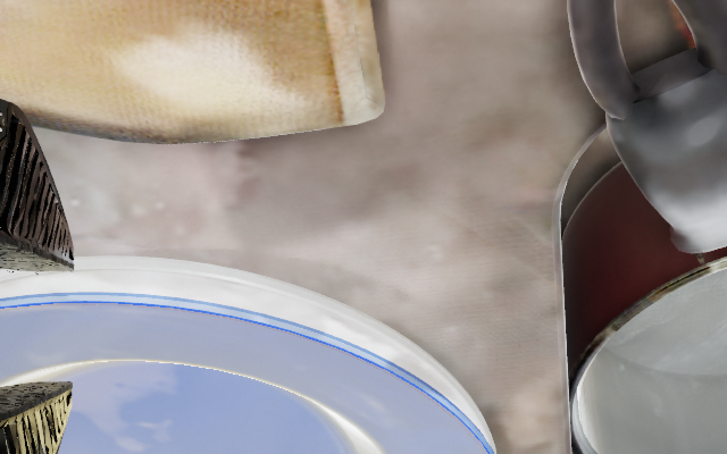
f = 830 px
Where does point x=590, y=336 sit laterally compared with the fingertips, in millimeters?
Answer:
153 to the right
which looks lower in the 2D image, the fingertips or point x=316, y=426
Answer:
point x=316, y=426
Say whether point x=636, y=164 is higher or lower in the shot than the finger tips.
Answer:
higher
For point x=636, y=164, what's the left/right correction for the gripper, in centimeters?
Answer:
14.1 to the right
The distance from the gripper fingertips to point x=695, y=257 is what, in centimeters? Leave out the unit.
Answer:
22.9
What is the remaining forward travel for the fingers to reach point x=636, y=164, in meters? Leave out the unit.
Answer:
0.019
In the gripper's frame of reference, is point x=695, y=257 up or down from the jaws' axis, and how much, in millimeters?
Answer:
24 up
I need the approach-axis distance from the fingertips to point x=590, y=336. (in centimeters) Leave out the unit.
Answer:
16.3
